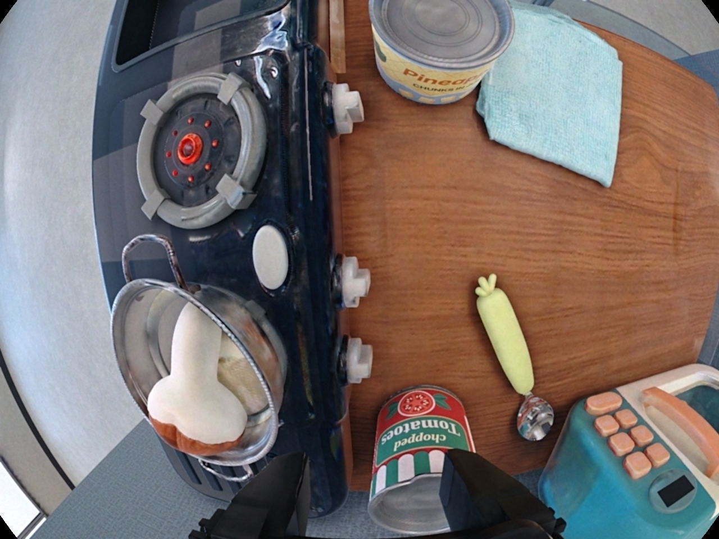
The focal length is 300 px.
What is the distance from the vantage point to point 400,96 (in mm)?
156

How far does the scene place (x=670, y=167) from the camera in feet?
0.453

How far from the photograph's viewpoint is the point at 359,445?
216mm

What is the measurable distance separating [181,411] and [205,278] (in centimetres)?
6.9

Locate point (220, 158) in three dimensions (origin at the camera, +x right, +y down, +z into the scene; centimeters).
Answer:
(-6.6, -5.3, 12.5)

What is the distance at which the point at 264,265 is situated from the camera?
0.437 ft

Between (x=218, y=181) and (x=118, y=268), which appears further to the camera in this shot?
(x=118, y=268)

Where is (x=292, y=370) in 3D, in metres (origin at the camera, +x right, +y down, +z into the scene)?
(-0.035, 0.053, 0.149)

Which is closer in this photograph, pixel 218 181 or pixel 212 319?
pixel 212 319

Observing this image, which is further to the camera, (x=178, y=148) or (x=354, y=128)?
(x=354, y=128)

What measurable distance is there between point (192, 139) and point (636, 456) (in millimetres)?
314

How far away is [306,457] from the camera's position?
3.56 inches

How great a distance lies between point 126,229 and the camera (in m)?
0.142

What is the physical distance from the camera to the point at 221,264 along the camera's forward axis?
140 millimetres

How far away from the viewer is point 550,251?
16.7 cm

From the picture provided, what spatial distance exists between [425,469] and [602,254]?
0.593 feet

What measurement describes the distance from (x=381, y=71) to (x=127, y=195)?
0.540ft
